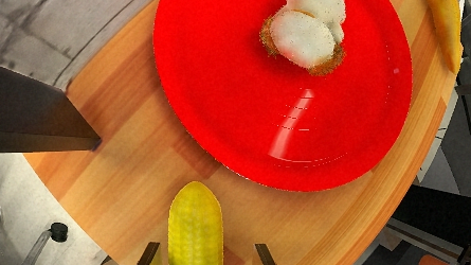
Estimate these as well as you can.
Query: Operator question: is point (410,241) to the gripper's left in this view? True or false?
Result: false
Query: For the fingers to point straight at point (222,184), how much horizontal and vertical travel is needed? Reply in plain English.
Result: In the plane normal to the approach direction, the tool must move to align with point (222,184) by 9 millimetres to the right and 42 millimetres up.
Query: Which one, up or down in the camera frame, makes the tool point straight at point (410,241)? Reply in plain English.
Result: To aim directly at point (410,241), the end effector must shift, in its own camera frame, down.
